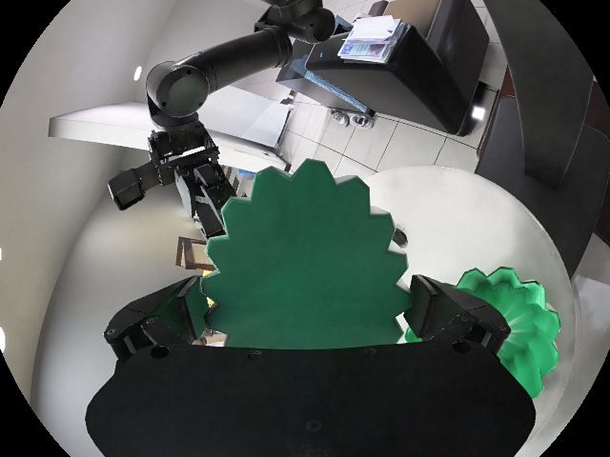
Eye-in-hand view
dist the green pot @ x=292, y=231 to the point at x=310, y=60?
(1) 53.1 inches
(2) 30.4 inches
1
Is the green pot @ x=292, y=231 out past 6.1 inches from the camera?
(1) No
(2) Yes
1
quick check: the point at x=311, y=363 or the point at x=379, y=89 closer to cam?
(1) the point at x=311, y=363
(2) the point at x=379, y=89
1
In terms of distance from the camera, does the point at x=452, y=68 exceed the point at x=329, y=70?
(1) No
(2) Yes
1
